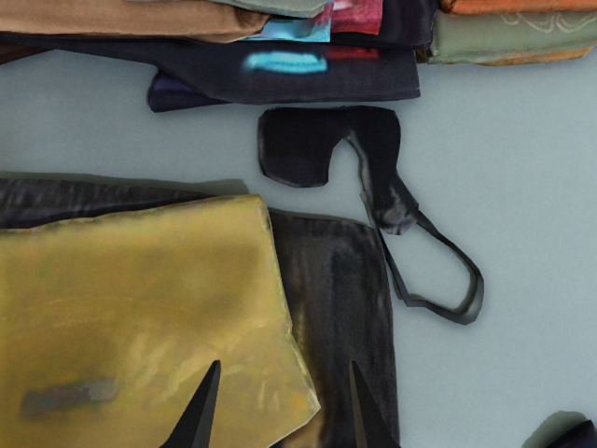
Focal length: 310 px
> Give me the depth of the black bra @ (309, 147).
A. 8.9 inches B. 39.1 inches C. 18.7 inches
A
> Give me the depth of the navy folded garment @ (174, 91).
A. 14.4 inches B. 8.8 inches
B
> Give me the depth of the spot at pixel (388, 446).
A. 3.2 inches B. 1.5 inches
A
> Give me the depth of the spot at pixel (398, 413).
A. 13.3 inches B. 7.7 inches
B
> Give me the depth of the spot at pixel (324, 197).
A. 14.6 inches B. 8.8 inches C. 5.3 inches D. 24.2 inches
B
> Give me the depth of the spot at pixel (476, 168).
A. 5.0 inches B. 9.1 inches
B
